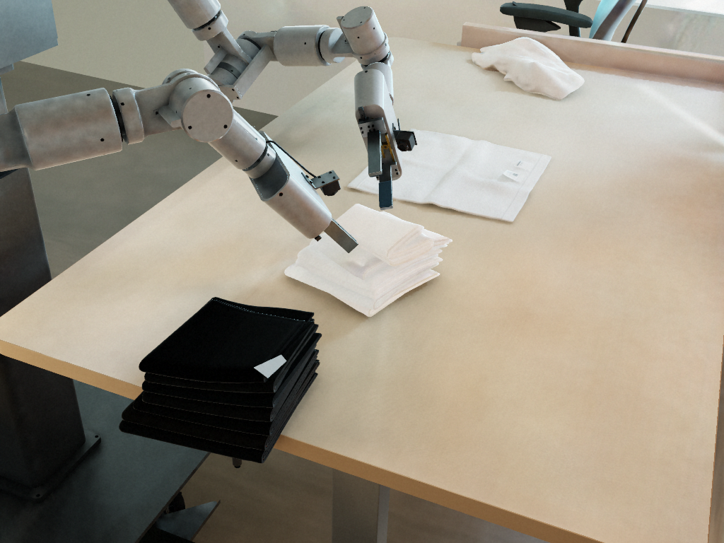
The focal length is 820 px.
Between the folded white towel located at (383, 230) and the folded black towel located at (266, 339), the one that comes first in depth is the folded black towel.
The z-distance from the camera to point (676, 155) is 5 feet.
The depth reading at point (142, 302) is 4 feet.
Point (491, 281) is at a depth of 4 feet.
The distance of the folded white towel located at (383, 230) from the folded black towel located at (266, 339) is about 1 foot.
